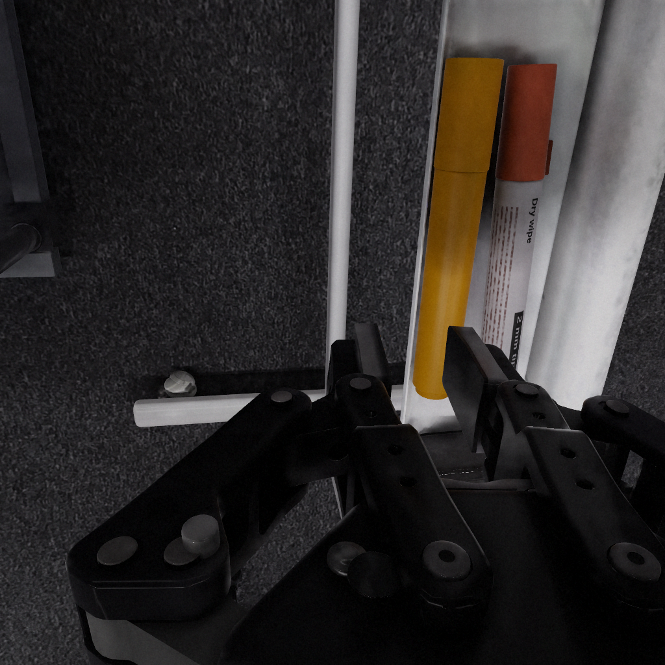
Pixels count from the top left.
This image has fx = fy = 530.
[request] What's the straight distance from the yellow-orange marker at (451,264) over to the white marker at (505,327)?
[reply] 1.7 inches.
[request] For this image, determine the depth of the yellow-orange marker at (451,264).
[reply] 8.3 inches.
[request] How far is the spot at pixel (152,620) to the spot at pixel (481,575)?
[reply] 1.8 inches.
[request] Let me know the depth of the white marker at (505,327).
[reply] 9.1 inches.
[request] Let me know the depth of the spot at pixel (526,631).
[reply] 2.7 inches.
